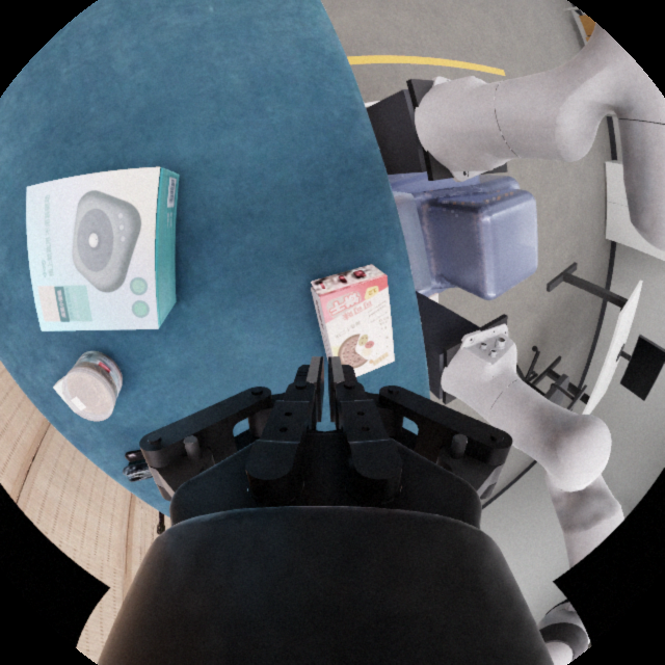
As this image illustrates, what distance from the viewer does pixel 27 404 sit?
20.86 inches

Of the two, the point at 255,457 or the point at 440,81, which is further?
the point at 440,81

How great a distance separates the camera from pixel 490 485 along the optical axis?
0.249 ft

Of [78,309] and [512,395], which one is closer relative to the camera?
[78,309]

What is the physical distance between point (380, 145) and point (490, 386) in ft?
1.635

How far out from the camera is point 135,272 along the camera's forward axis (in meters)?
0.228

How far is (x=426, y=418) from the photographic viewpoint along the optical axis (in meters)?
0.094

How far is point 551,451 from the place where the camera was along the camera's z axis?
0.999 ft

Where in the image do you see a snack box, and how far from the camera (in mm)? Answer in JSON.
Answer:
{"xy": [350, 334], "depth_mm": 398}

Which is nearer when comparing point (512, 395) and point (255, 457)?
point (255, 457)

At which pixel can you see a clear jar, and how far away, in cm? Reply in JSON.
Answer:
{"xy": [106, 369], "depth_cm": 29.8}

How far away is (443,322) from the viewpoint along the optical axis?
2.134 ft

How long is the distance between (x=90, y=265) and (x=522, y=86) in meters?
0.489

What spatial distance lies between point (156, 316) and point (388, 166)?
447 millimetres

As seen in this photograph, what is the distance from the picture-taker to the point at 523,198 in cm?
43.2

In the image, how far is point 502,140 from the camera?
23.6 centimetres

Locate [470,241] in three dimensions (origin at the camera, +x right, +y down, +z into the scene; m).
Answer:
(0.265, -0.175, 0.476)

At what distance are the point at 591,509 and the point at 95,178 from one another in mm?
755

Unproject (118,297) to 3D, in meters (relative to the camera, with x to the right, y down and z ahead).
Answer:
(-0.220, -0.036, 0.230)
